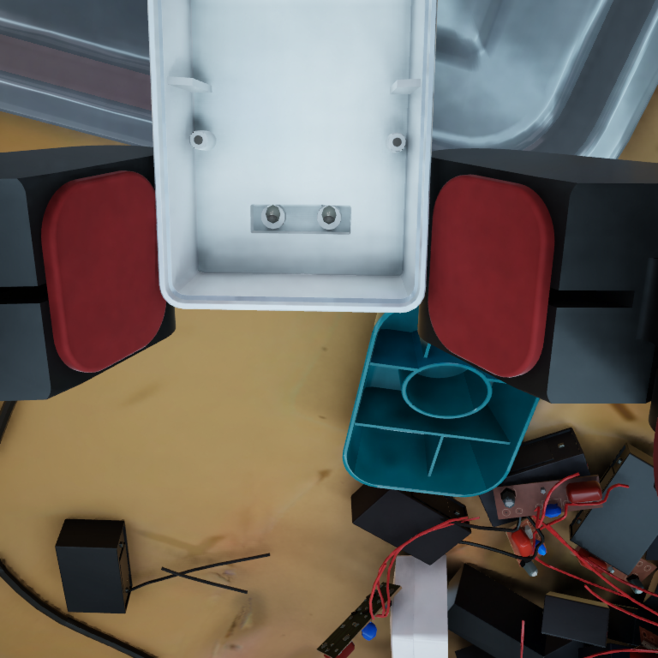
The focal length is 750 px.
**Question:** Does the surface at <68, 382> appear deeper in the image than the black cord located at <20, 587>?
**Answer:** no

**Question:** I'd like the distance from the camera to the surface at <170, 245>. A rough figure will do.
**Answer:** about 15 centimetres

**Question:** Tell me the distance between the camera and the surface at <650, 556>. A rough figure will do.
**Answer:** about 34 centimetres

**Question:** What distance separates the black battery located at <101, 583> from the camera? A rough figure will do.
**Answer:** about 36 centimetres

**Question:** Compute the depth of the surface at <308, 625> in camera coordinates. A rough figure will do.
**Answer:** about 40 centimetres

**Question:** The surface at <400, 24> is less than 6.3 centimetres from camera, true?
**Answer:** no

